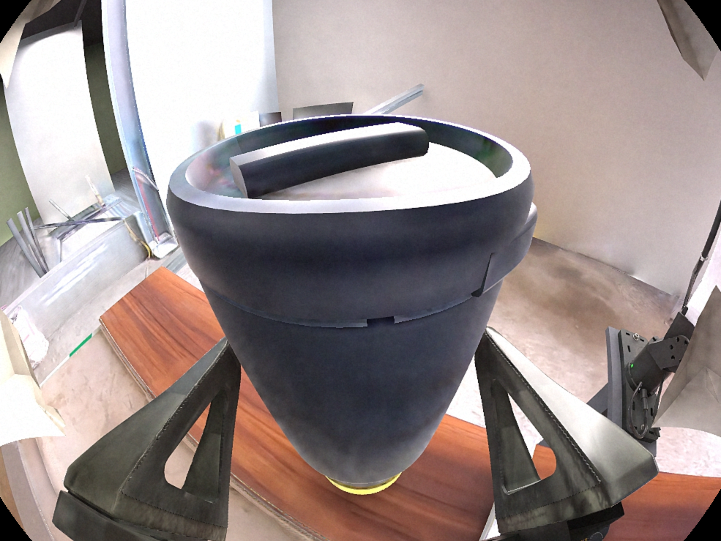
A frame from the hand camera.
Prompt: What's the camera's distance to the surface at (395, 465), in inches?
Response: 4.6 in

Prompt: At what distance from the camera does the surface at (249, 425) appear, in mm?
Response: 274 mm

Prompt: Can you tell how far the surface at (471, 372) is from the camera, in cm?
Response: 128.3 cm

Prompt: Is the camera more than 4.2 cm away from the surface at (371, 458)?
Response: yes

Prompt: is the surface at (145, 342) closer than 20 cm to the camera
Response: no

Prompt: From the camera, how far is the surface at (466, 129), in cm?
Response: 8.5 cm

